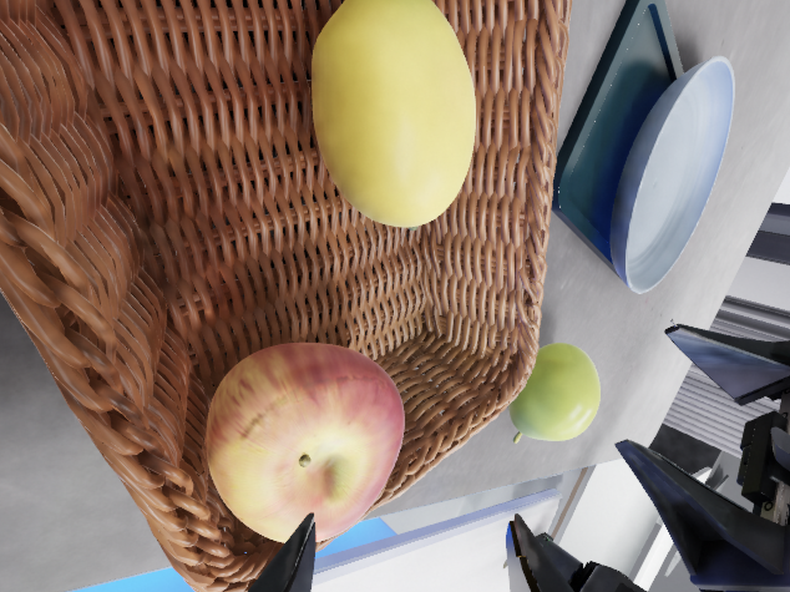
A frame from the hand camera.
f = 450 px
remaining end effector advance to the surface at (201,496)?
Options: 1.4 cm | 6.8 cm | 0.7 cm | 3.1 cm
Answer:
3.1 cm
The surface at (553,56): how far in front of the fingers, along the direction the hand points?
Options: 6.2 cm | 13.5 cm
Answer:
13.5 cm
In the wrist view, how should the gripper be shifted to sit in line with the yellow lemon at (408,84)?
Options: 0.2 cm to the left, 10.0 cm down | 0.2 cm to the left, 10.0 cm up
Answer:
0.2 cm to the left, 10.0 cm up
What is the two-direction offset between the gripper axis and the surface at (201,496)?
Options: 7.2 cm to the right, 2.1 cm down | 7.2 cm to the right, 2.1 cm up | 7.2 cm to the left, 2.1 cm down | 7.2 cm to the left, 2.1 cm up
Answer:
7.2 cm to the left, 2.1 cm down
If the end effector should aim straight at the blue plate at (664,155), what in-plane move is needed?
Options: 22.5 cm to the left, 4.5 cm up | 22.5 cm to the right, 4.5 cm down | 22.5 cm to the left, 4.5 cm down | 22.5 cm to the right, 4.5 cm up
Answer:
22.5 cm to the right, 4.5 cm up
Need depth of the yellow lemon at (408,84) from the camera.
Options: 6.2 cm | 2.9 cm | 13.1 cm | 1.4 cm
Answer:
13.1 cm
